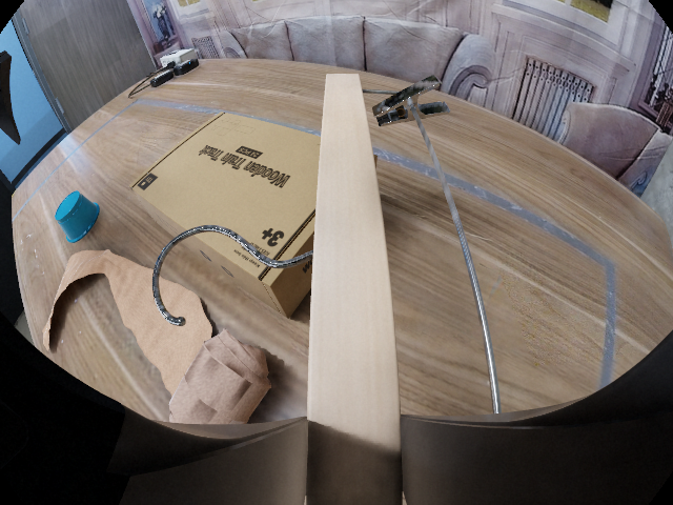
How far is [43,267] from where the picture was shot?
251mm

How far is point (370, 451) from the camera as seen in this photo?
0.06 meters

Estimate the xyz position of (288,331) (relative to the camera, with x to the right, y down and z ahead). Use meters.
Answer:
(-0.038, 0.063, 0.211)

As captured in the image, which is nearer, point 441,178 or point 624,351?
point 441,178

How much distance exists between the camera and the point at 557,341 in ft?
0.62

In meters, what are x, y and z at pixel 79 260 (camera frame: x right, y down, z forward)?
(-0.332, 0.010, 0.247)

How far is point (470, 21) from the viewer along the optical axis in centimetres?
32.0

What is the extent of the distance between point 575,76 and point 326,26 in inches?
19.45

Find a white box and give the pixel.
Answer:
[171,62]

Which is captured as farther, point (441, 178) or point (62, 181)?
point (62, 181)

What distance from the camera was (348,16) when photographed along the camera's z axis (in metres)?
0.41

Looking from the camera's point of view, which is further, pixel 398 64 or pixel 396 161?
pixel 398 64

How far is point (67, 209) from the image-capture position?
25.2 cm

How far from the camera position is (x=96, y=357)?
0.627 feet

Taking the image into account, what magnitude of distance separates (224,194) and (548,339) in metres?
0.31

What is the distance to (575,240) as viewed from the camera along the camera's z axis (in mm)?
249

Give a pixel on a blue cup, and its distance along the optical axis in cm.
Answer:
(69, 219), 25.2 cm

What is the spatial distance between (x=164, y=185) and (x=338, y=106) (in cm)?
17.7

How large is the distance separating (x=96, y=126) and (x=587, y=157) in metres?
1.15

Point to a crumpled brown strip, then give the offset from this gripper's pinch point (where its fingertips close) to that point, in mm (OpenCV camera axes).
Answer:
(192, 381), offset (-96, 25, 70)

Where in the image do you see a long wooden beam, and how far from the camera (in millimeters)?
(354, 370), 77 millimeters
